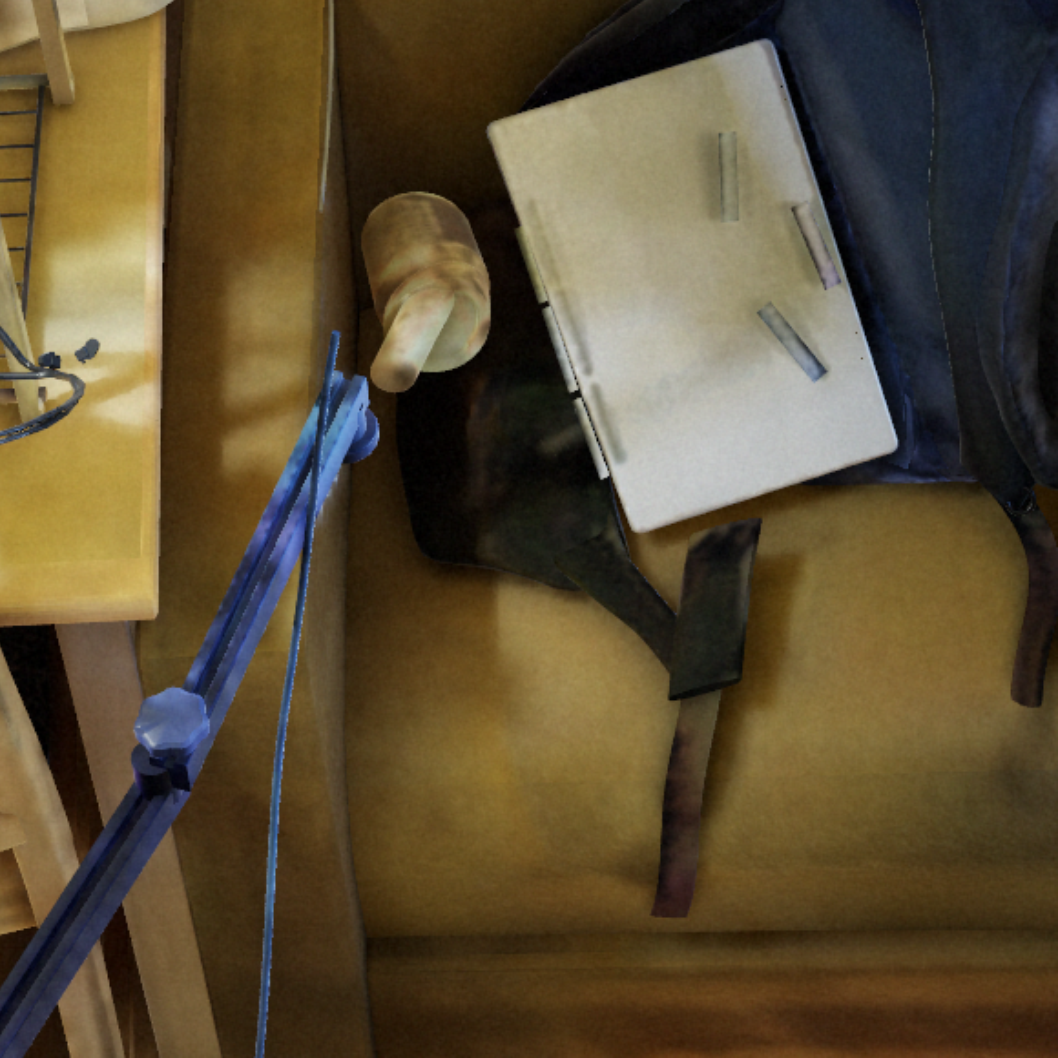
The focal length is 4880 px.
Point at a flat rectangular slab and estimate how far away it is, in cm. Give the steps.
Pixel: (737, 320)
Edge pixels: (626, 80), (756, 496)
Size in the image = √((756 - 626)² + (496 - 80)²) = 436 px
Real size ≈ 29.9 cm
Depth = focal length · real size / size in the image = 4880 · 29.9 / 436 = 334.7 cm
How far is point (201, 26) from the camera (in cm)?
344.9
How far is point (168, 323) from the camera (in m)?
3.274
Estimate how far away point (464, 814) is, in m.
3.318
